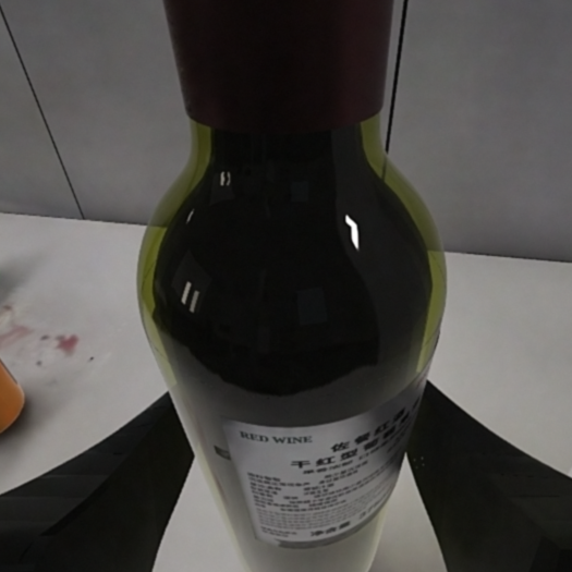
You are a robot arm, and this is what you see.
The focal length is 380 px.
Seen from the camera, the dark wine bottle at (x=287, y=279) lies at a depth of 2.0 inches.
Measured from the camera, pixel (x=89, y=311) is 15.5 inches away.
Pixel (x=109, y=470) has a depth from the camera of 2.9 inches.
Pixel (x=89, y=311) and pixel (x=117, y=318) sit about 1.3 inches from each other.
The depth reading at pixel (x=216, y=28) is 1.6 inches.
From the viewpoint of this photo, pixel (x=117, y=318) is 15.0 inches away.
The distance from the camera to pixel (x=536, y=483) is 2.5 inches.
